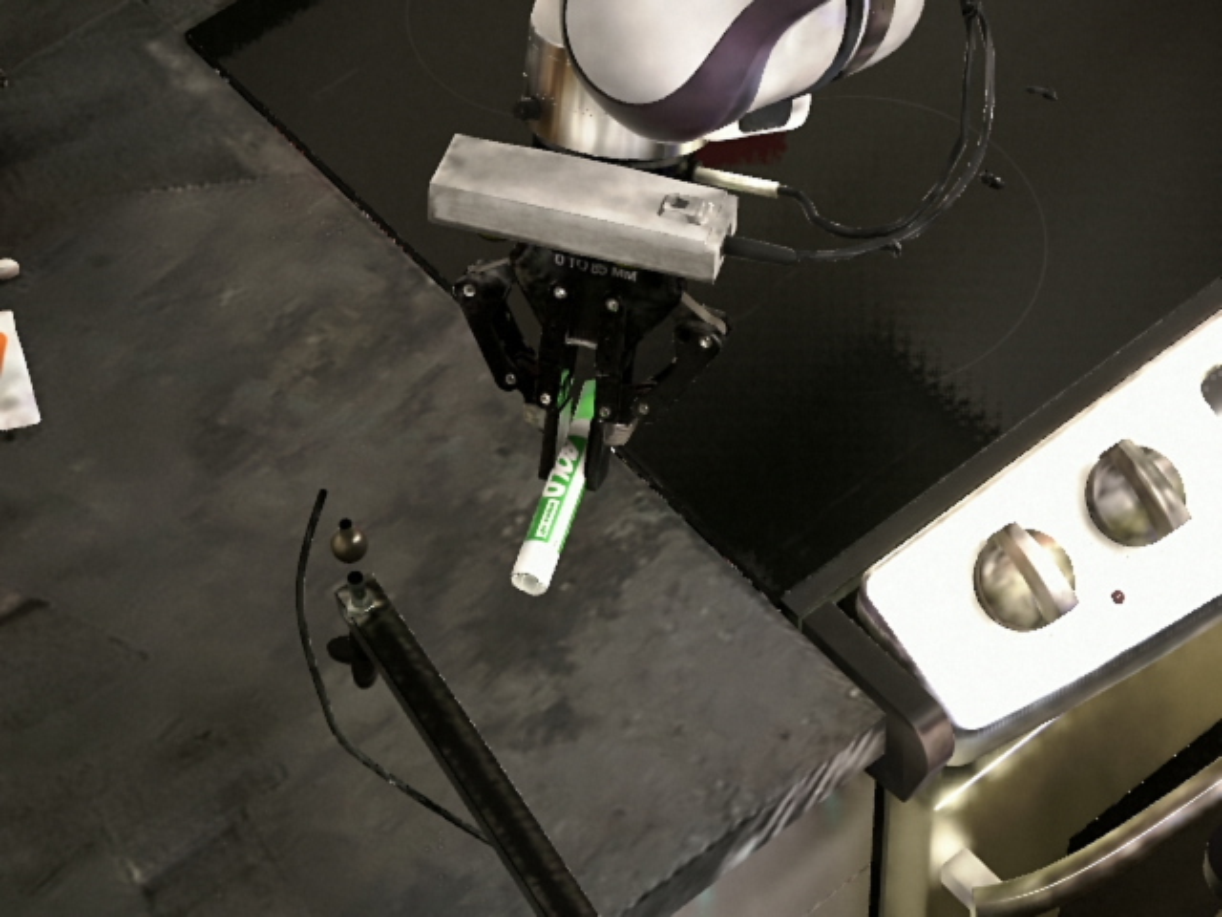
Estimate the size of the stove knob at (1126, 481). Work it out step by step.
Actual size ≈ 5.4 cm
Edge pixels: (1105, 449), (1164, 538)
Size in pixels = √((1164 - 1105)² + (538 - 449)²) = 107 px
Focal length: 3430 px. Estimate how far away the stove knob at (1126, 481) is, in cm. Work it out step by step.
Distance = focal length · actual size / size in pixels = 3430 · 5.4 / 107 = 173.1 cm
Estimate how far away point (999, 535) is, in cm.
170.5
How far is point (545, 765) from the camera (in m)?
1.659
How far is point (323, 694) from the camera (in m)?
1.524
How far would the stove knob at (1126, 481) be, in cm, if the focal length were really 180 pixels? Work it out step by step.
Distance = focal length · actual size / size in pixels = 180 · 5.4 / 107 = 9.1 cm
